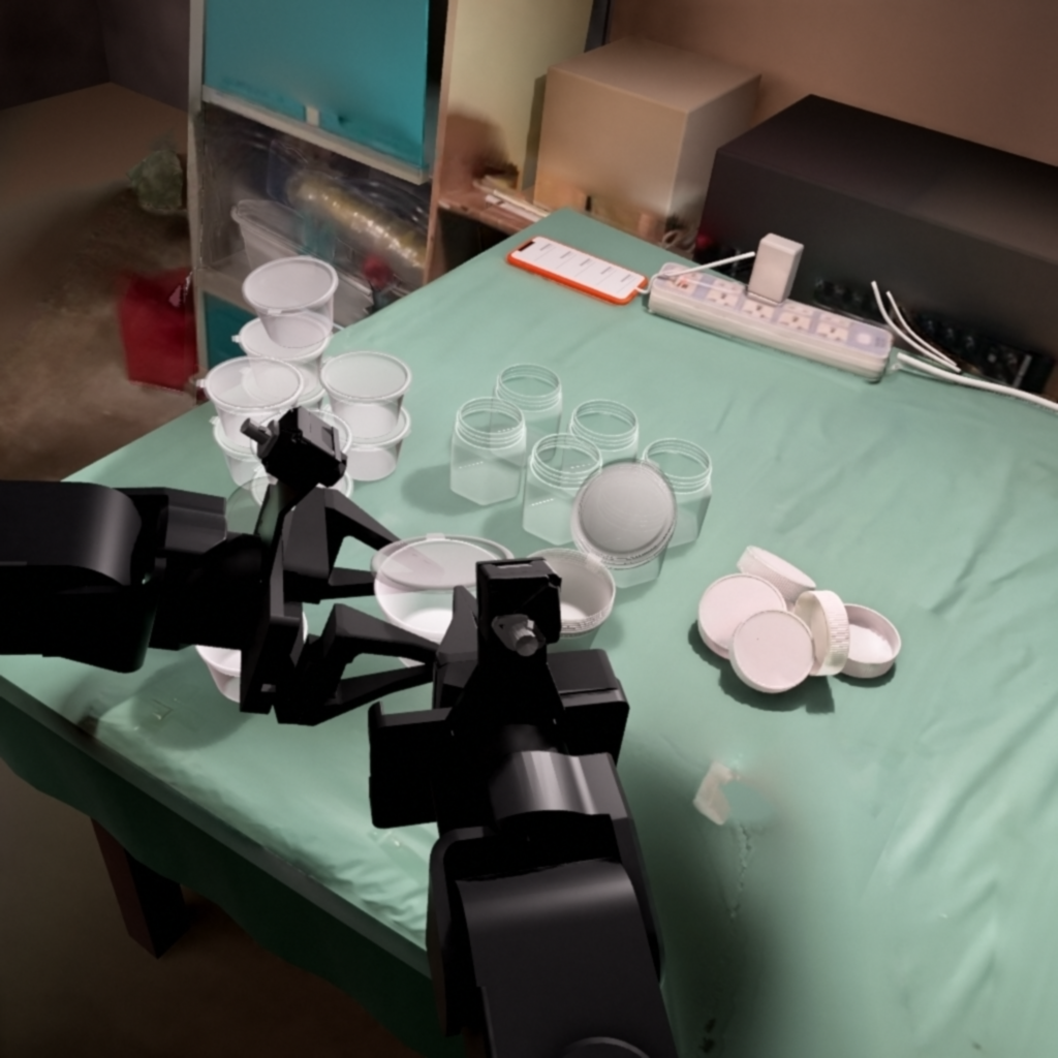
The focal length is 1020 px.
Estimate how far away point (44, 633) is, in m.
0.442
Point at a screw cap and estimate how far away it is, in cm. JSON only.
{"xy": [761, 646], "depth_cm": 69.1}
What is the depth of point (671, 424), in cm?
93.1
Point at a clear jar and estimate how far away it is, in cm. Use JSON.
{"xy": [479, 421], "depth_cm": 83.3}
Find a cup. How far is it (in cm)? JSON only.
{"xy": [307, 314], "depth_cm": 78.0}
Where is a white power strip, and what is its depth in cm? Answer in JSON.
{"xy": [785, 329], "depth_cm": 103.1}
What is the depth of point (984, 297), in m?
1.055
